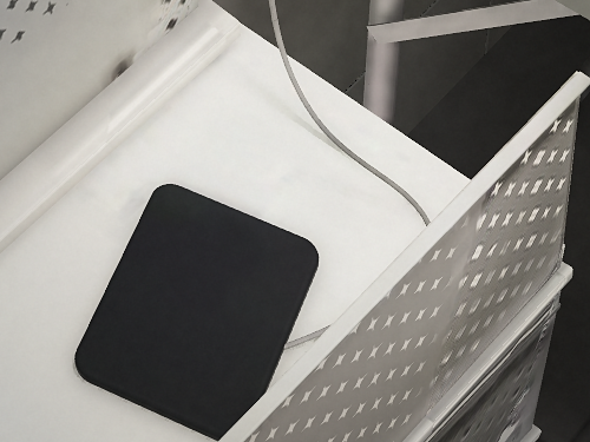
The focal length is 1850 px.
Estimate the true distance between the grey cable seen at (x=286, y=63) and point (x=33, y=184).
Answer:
17.6 cm
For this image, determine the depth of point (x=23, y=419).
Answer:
109.0 cm
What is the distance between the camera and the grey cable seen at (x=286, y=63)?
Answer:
115.7 cm
